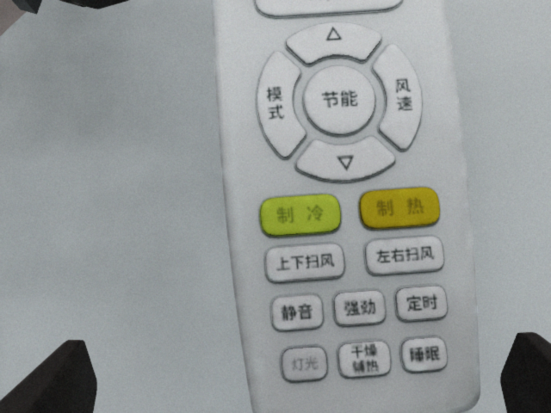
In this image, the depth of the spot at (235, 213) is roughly 10.7 cm.
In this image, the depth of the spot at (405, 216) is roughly 10.6 cm.
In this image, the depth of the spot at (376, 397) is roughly 10.2 cm.
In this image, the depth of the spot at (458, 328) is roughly 10.4 cm.
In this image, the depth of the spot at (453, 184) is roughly 10.9 cm.
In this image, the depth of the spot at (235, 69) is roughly 11.2 cm.
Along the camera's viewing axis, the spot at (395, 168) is 10.9 cm out.
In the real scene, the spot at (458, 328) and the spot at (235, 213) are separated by 4.9 cm, point to point.
